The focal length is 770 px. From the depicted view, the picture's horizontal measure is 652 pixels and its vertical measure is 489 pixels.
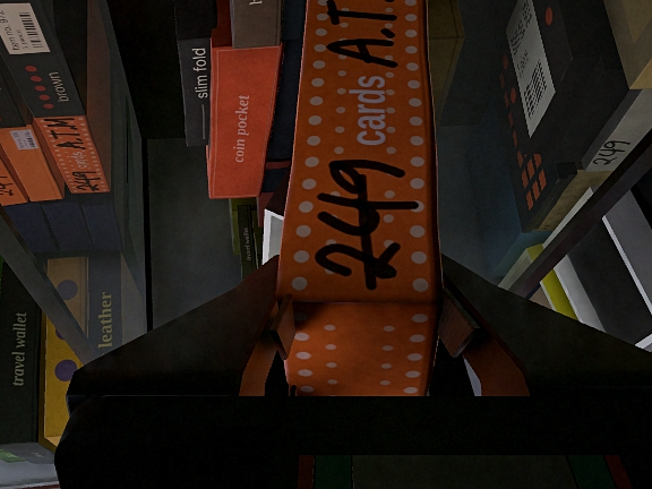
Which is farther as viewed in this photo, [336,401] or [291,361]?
[291,361]

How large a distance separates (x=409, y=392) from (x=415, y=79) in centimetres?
6.5

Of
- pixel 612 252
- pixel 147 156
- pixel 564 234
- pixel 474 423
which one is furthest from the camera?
pixel 147 156

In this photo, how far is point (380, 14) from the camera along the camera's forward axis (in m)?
0.18

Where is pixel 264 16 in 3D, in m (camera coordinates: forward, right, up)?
(0.369, -0.030, 0.110)

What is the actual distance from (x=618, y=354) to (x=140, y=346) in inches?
2.43

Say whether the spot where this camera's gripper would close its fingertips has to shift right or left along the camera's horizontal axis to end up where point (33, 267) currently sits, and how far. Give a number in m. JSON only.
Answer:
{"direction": "left", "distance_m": 0.109}

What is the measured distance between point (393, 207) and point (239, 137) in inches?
13.23

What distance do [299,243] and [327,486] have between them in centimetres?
6.4

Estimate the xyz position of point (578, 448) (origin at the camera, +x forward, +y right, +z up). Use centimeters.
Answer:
(8.0, 2.7, -2.2)

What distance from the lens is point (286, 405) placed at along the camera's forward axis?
8.6cm

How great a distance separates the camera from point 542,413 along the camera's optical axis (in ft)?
0.28

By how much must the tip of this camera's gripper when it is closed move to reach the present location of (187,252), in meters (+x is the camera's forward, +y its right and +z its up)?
(0.552, -0.138, 0.001)

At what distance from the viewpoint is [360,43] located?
0.17m

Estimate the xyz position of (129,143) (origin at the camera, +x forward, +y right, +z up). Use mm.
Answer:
(643, -165, 85)

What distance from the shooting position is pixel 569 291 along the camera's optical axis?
61.7 cm

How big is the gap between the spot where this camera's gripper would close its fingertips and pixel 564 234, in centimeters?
15.9

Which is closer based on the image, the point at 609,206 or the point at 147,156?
the point at 609,206

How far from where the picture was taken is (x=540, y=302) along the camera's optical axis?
66.1 centimetres

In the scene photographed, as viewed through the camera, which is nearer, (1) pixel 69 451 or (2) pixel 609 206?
(1) pixel 69 451

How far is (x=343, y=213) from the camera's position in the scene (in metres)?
0.14

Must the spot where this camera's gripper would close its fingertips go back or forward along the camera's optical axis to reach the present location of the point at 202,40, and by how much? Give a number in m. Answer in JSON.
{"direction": "forward", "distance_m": 0.240}

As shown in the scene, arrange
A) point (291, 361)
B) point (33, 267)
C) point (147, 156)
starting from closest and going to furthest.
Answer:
point (291, 361) < point (33, 267) < point (147, 156)

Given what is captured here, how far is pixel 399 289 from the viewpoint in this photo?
129 millimetres

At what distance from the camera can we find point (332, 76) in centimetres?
16.2
